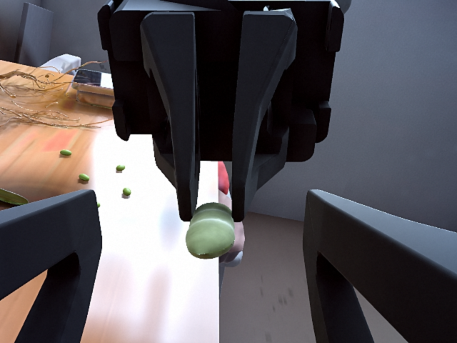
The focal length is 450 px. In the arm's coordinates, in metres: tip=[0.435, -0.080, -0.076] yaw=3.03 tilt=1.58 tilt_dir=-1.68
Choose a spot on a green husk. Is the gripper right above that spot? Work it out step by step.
Green husk: pixel (6, 197)
Going straight down, the gripper lands at: (194, 250)
Offset right in the image ≈ -0.137 m
Offset up in the image ≈ 0.228 m
Image right, in the arm's axes = (cos(yaw), sin(yaw)) = (cos(3.03), sin(3.03)) = (-0.994, 0.111)
Image up, in the arm's axes = (-sin(yaw), cos(yaw)) = (-0.111, -0.994)
Move = offset right × image right + offset up × image up = -0.137 × (-0.994, 0.111) + 0.228 × (-0.111, -0.994) = (0.111, -0.242) m
New position = tip + move = (0.435, -0.080) + (0.111, -0.242) = (0.546, -0.322) m
Distance to move = √(0.111² + (-0.242)²) = 0.266 m
Lined up (within 0.02 m)? 0.266 ≥ 0.02, so no
